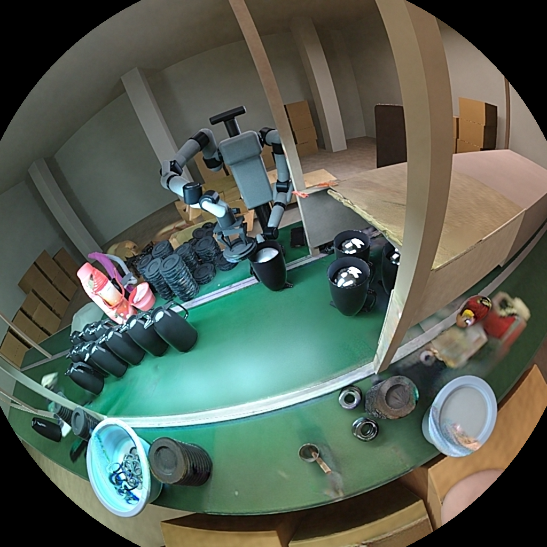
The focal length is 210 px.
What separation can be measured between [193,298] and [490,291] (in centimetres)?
134.6

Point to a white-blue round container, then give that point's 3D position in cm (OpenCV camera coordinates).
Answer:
(447,422), at (38.3, 32.8, 25.9)

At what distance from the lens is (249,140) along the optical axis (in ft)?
2.80

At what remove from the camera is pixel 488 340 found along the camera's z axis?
0.41m

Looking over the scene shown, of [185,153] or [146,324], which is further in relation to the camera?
[185,153]

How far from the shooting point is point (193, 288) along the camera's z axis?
0.98 meters

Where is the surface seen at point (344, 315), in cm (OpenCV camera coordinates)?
(24.8, 14.6, 68.9)

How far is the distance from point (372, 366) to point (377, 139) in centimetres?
214.3

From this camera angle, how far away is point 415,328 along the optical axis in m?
0.56

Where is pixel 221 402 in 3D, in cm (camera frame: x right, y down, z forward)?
(-17.0, 42.7, 58.8)

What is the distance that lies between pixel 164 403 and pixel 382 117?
8.516ft

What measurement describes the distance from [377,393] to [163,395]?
29.53 inches

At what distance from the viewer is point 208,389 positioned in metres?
0.63

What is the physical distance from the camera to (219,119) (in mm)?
782

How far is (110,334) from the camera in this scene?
710 millimetres

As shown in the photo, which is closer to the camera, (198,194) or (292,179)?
(198,194)

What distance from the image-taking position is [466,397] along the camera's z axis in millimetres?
274

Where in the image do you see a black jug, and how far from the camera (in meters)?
(351, 283), 0.569 meters

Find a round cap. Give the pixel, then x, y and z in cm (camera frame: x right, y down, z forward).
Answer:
(243, 252), at (-10.0, -7.1, 69.7)
